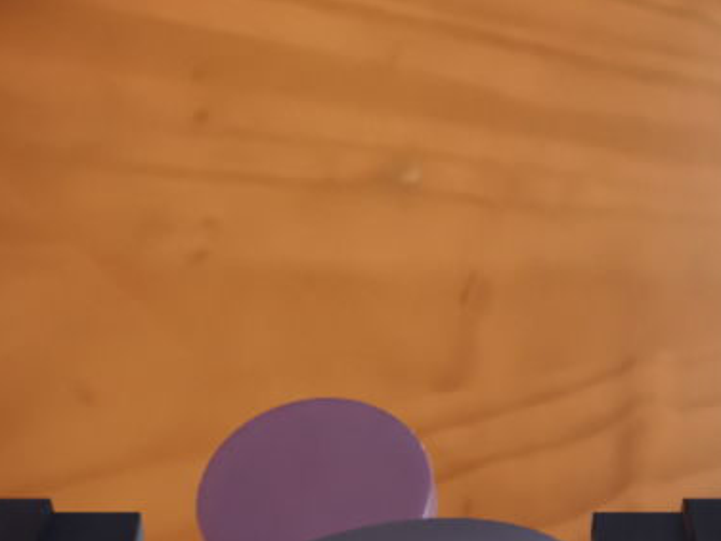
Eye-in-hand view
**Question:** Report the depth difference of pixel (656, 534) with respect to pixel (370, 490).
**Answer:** Around -6.5 centimeters, I think.

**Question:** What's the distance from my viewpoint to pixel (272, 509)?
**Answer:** 17.6 centimeters.

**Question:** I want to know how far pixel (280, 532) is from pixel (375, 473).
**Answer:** Just about 1.5 centimeters.

